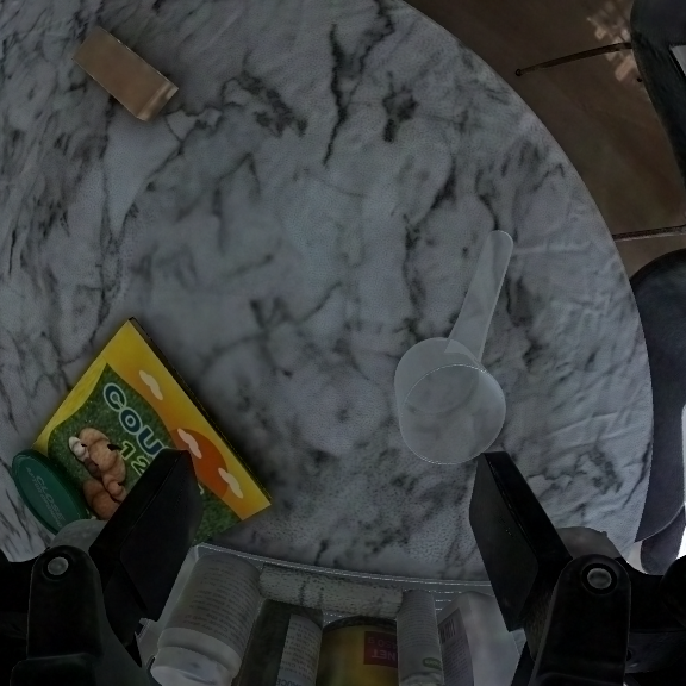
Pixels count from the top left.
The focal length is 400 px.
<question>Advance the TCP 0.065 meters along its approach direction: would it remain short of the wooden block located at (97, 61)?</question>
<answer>yep</answer>
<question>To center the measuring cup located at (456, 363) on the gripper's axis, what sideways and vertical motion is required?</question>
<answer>right: 0.046 meters / up: 0.005 meters</answer>
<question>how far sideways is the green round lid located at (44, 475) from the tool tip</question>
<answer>left: 0.229 meters</answer>
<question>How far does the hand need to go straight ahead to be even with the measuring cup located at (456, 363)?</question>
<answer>0.061 meters</answer>
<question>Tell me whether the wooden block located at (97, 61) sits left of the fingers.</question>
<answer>yep</answer>
